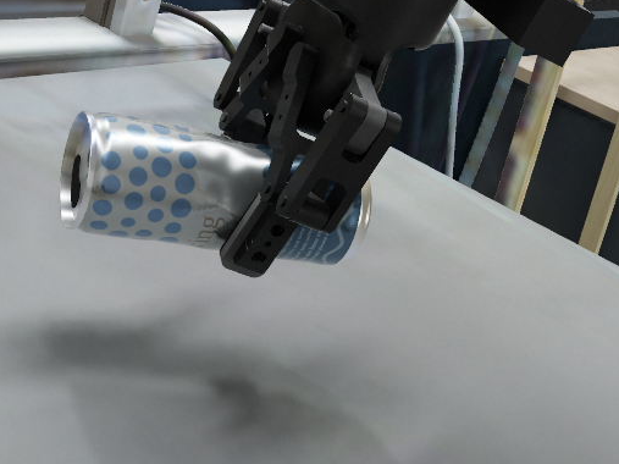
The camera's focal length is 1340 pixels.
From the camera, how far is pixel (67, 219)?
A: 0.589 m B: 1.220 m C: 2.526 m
A
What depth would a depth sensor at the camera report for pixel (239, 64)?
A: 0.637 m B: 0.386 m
A
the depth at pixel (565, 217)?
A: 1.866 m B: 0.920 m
A
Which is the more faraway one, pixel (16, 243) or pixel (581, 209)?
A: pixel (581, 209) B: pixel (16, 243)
A
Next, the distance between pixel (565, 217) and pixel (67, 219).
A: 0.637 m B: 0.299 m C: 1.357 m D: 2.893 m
C
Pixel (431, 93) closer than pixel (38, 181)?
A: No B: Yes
A
